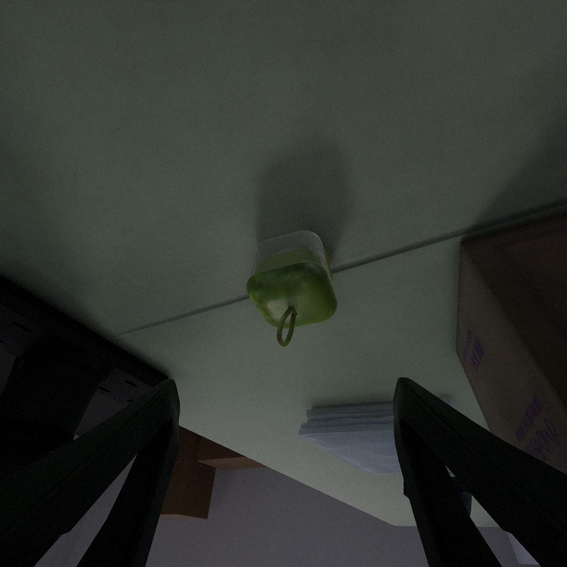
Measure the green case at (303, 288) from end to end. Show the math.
Actual size ≈ 4.5 cm
Edge pixels: (261, 315), (327, 274)
Size in pixels = √((327 − 261)² + (315 − 274)²) = 78 px
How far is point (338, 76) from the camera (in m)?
0.12
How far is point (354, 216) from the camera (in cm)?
16.5
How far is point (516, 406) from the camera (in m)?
0.15
